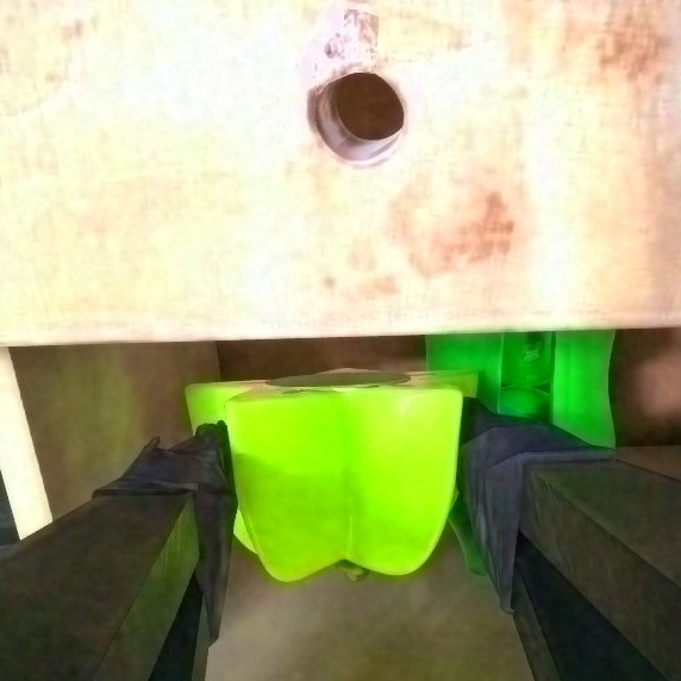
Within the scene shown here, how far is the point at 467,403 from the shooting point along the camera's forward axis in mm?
138

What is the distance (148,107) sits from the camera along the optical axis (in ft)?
0.31

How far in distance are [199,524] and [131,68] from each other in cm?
5.3

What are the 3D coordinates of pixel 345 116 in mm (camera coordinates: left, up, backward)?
(-1, 42, -185)

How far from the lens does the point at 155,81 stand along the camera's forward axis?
0.09 metres

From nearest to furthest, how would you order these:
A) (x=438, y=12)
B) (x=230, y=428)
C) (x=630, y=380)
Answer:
1. (x=438, y=12)
2. (x=230, y=428)
3. (x=630, y=380)

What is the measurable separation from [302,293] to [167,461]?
3.5 cm

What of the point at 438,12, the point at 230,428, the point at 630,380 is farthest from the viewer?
the point at 630,380

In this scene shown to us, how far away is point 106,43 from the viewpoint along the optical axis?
9.2 centimetres

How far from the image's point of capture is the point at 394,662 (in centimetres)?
15.0

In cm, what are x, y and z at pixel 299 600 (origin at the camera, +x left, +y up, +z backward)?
(0.7, -4.5, -16.7)

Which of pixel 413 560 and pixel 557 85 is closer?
pixel 557 85

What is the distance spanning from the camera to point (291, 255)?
0.10 metres

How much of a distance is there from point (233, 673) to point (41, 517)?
0.145 feet

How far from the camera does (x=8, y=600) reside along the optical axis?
83 mm

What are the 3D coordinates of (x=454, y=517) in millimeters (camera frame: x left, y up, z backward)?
(-20, -31, -167)

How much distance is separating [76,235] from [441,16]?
0.137ft

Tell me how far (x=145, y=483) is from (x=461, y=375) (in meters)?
0.06

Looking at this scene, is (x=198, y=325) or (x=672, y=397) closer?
(x=198, y=325)

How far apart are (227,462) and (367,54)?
64 mm

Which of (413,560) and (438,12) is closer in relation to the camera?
(438,12)

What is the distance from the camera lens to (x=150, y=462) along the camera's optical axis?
12.0 centimetres

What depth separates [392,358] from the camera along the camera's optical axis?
0.20 meters
